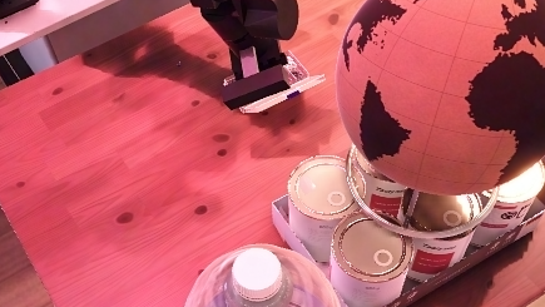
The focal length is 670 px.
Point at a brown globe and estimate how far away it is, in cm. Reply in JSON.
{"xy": [480, 73], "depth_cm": 58.2}
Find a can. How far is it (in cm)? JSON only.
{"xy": [378, 260], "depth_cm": 78.5}
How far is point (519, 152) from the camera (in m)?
0.622
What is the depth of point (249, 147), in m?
1.025
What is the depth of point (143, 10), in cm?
145.4
